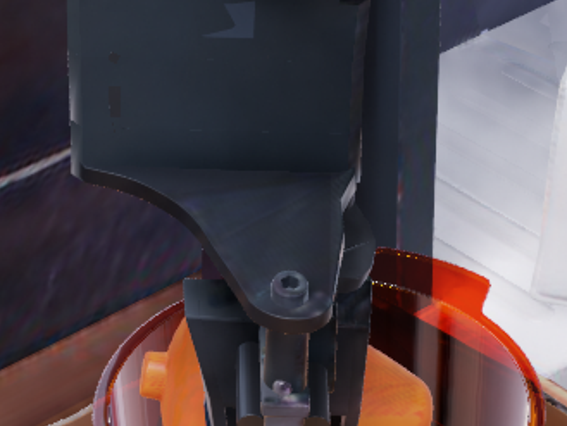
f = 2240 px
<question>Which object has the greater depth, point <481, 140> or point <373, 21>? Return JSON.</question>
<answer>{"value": "point <481, 140>"}</answer>
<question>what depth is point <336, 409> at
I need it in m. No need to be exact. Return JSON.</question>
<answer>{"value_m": 0.37}</answer>
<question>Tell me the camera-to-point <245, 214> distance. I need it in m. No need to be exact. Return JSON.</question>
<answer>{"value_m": 0.35}</answer>
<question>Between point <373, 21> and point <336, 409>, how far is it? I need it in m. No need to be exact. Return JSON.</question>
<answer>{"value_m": 0.13}</answer>
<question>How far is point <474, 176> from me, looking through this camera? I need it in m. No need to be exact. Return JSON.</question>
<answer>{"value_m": 0.56}</answer>
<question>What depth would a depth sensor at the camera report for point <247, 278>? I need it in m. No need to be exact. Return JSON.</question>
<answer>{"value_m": 0.34}</answer>
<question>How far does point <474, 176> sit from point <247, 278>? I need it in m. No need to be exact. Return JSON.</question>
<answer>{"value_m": 0.23}</answer>
